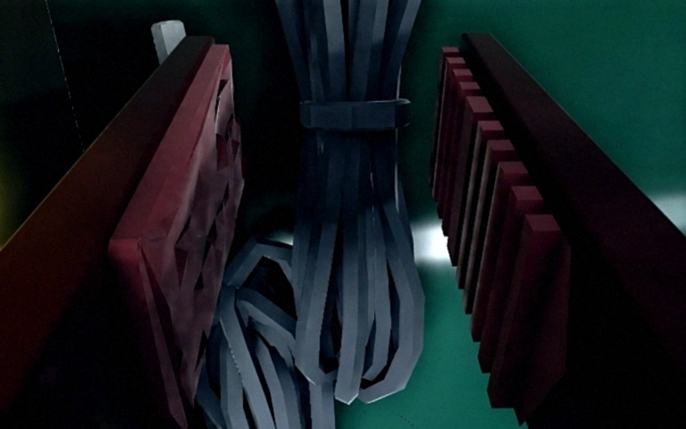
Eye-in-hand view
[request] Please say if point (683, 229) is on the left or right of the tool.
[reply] Right.
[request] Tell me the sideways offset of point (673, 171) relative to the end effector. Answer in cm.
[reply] Right: 5.7 centimetres.
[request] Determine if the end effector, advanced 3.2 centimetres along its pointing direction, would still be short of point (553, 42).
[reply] No.
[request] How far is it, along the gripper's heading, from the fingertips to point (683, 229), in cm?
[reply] 0.5 centimetres.
